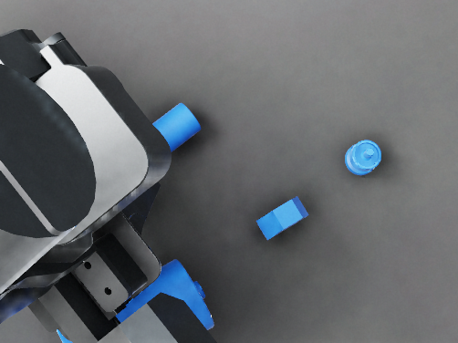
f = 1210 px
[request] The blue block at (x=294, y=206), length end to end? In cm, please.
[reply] around 2.1 centimeters
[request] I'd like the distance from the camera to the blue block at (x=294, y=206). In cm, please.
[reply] around 51.7 centimeters
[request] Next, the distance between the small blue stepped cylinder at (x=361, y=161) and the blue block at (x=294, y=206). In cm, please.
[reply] around 4.1 centimeters
